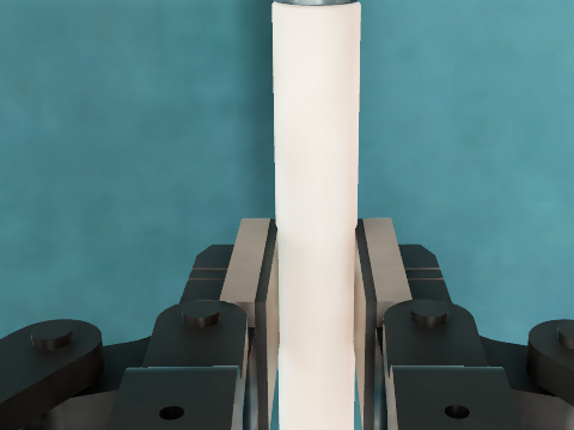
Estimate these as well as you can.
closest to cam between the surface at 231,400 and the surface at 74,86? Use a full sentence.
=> When the surface at 231,400 and the surface at 74,86 are compared by distance to the camera, the closer is the surface at 231,400.
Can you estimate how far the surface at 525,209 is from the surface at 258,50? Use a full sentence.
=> The vector from the surface at 258,50 to the surface at 525,209 has a length of 7.7 cm.
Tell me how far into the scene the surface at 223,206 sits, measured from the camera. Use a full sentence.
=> The depth at the surface at 223,206 is 22.4 cm.
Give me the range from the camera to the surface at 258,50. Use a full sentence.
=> The distance between the camera and the surface at 258,50 comes out to 21.0 cm.
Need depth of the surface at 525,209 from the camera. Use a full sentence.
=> The depth of the surface at 525,209 is 22.2 cm.
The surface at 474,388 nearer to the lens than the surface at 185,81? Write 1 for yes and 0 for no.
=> 1
